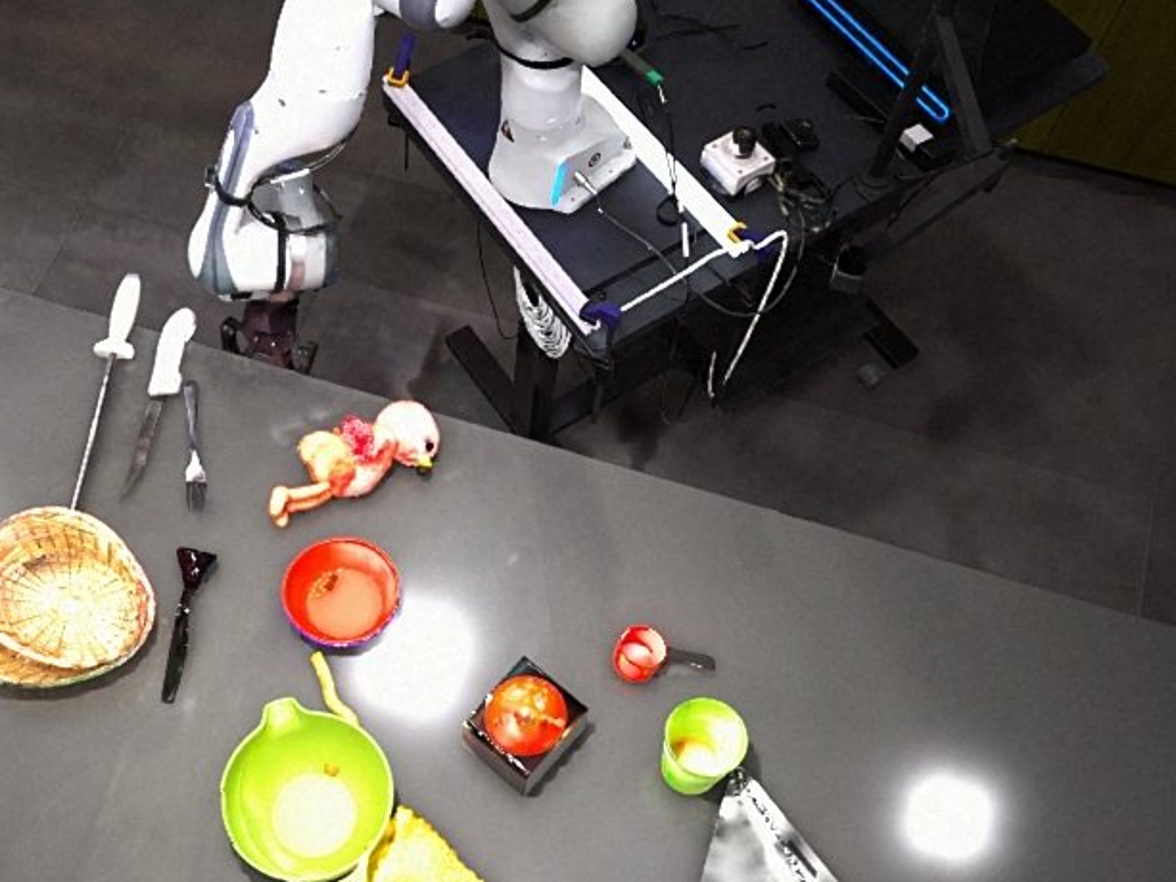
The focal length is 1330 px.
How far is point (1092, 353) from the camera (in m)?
2.881
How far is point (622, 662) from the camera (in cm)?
156.0
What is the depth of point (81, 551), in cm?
165.3
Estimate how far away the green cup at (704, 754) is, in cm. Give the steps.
Real span ≈ 10.8 cm
Edge pixels: (704, 698), (704, 791)
Span in pixels = 791 - 698 = 93 px
Distance = focal length × real span / span in pixels = 1330 × 10.8 / 93 = 154.5 cm
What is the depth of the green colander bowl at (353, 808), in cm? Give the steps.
Real span ≈ 18.6 cm
Edge pixels: (277, 877), (339, 717)
Span in pixels = √((339 - 277)² + (877 - 717)²) = 172 px
Distance = focal length × real span / span in pixels = 1330 × 18.6 / 172 = 143.8 cm
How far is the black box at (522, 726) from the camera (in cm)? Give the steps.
Real span ≈ 12.7 cm
Edge pixels: (487, 766), (560, 684)
Span in pixels = √((560 - 487)² + (766 - 684)²) = 110 px
Distance = focal length × real span / span in pixels = 1330 × 12.7 / 110 = 153.6 cm
